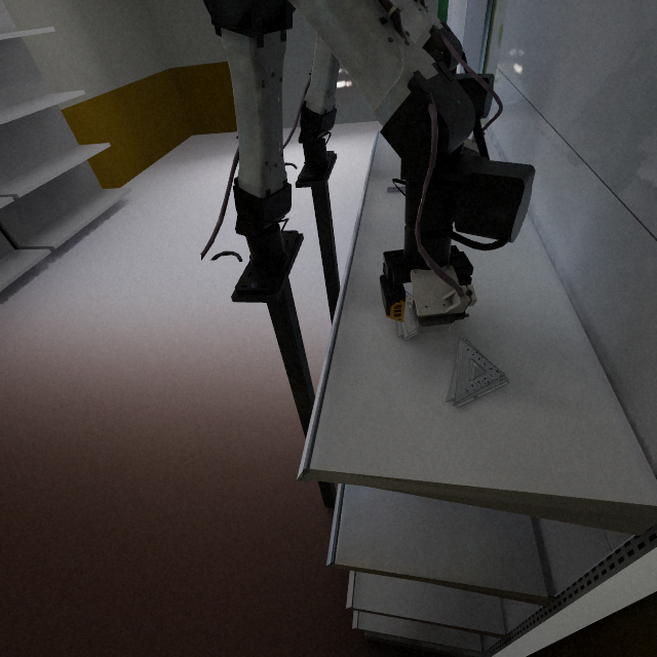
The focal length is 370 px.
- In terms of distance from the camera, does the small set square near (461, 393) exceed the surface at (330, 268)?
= nope
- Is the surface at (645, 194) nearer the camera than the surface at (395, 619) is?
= yep
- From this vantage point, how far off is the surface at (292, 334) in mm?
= 775
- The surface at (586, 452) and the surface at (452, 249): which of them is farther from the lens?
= surface at (452, 249)
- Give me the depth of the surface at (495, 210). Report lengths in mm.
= 359
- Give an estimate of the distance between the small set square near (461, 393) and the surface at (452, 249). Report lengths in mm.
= 189
